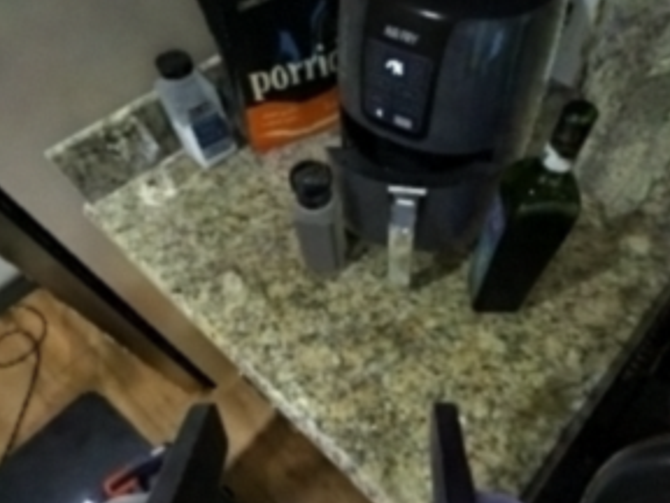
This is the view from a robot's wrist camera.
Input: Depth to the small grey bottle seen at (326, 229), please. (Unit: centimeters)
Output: around 56.7 cm
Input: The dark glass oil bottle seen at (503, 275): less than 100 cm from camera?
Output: yes
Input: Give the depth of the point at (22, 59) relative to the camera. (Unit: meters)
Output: around 0.638 m
